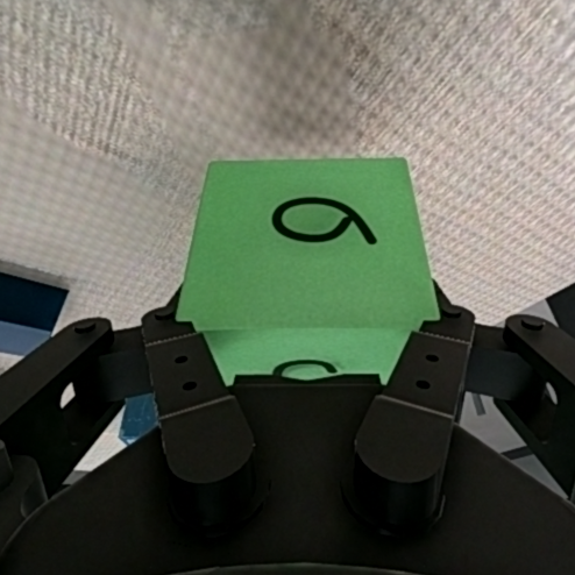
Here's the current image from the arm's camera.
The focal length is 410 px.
- Tell me the distance between the camera and the plain dark blue box @ (1, 302).
- 11.5 inches.
- In this picture, how far from the camera is the spot at pixel (184, 317)?
- 4.4 inches.
- What's the z-distance of the spot at pixel (349, 376) from the camera?
- 3.5 inches.
- I need the depth offset of the spot at pixel (520, 380) relative to the spot at pixel (274, 445), please.
- 1.2 inches.
- So which is further, the spot at pixel (362, 182) or the spot at pixel (80, 329)?
- The spot at pixel (362, 182).
